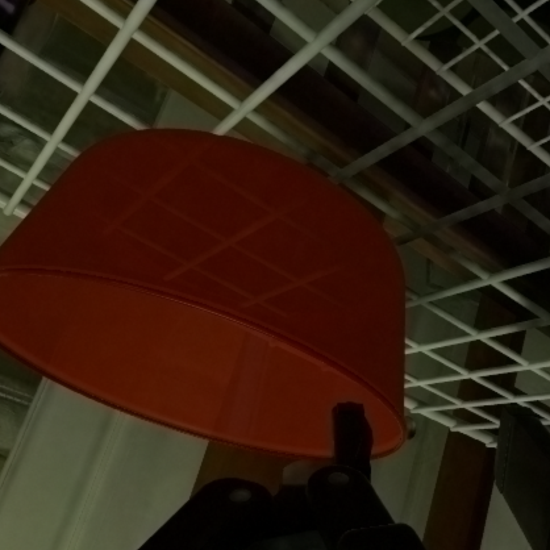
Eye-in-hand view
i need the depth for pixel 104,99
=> 154 mm
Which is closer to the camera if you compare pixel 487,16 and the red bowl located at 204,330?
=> pixel 487,16
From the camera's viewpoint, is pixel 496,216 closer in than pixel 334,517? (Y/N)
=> N
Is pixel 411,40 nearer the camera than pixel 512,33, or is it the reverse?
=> pixel 512,33
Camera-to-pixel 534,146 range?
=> 390 mm
